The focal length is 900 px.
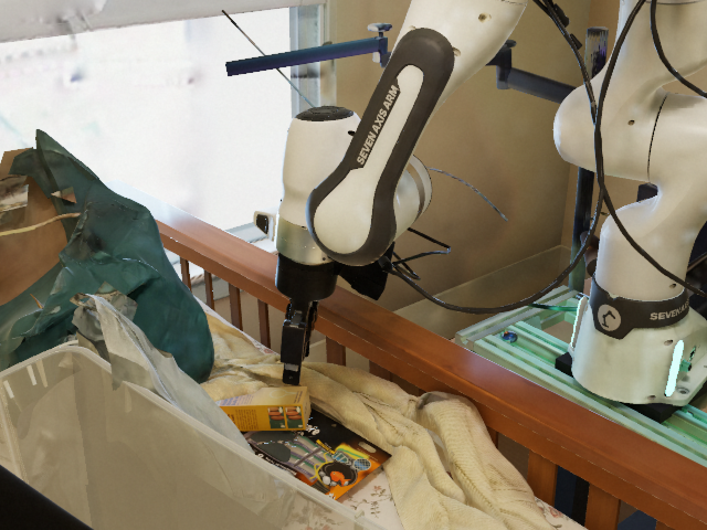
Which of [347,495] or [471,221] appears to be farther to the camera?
[471,221]

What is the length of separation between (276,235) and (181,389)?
0.219 m

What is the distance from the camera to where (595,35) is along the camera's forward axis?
1354mm

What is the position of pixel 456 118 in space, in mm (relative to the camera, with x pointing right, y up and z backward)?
(305, 432, -2665)

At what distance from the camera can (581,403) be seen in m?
1.191

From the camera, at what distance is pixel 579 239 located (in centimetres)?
149.1

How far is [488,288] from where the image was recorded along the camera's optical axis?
3038mm

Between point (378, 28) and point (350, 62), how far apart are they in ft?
3.324

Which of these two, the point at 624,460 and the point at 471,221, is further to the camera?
the point at 471,221

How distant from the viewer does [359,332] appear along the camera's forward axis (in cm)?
129.2

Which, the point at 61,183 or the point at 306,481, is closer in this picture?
the point at 306,481

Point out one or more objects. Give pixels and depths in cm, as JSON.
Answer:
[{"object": "yellow box", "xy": [281, 405], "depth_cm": 120.1}]

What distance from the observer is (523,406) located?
43.64 inches

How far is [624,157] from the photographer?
3.469 feet

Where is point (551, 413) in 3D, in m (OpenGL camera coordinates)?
(0.241, -0.180, -1.096)

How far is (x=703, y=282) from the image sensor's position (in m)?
1.185

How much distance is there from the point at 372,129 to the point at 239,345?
0.620 m

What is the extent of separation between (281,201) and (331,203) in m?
0.160
